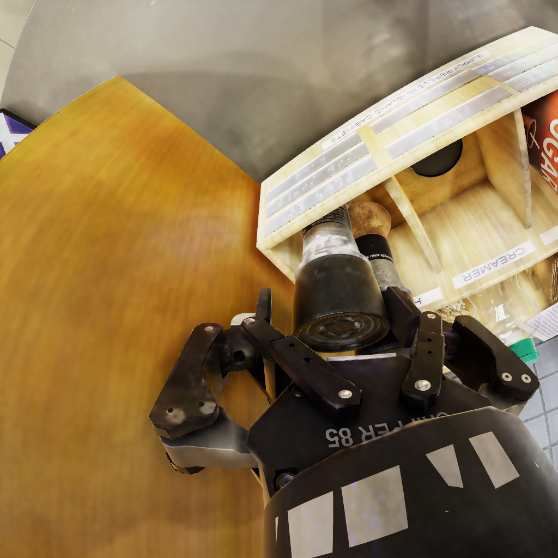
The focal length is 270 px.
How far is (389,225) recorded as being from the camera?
0.254m

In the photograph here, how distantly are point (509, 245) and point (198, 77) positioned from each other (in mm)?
288

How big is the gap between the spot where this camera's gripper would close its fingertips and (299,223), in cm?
5.1

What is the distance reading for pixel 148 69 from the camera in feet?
0.490

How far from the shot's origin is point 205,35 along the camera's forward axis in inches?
5.26

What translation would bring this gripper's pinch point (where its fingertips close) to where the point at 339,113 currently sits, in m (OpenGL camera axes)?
(0.017, 0.144, -0.016)

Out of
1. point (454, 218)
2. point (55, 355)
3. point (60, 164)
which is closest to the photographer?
point (55, 355)

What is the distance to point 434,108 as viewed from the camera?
12.7cm

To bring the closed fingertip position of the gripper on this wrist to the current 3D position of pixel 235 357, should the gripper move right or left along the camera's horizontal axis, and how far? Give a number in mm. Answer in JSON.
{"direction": "left", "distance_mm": 51}

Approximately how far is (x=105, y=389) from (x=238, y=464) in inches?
2.28

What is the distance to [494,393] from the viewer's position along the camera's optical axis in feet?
0.251

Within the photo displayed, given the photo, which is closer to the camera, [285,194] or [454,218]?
[285,194]

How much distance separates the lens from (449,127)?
0.371 ft

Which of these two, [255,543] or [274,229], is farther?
[274,229]

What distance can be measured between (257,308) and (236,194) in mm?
115

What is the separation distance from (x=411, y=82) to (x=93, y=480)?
291mm

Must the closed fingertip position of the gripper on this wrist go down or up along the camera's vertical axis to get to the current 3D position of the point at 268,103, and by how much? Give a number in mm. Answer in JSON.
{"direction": "up", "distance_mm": 148}

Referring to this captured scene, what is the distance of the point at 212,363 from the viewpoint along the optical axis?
101 millimetres

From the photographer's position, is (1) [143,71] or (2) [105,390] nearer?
(2) [105,390]

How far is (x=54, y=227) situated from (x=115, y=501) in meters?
0.113

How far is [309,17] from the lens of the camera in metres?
0.125

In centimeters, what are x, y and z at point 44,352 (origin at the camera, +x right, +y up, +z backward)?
(-8.4, -2.6, -7.0)

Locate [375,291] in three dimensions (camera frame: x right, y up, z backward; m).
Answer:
(0.054, -0.007, -0.147)

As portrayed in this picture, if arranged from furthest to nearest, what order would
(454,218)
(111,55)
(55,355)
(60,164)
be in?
(454,218), (111,55), (60,164), (55,355)

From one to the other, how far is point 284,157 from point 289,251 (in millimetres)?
86

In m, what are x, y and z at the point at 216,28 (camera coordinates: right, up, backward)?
(-0.044, 0.174, -0.130)

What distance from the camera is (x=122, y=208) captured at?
12.2cm
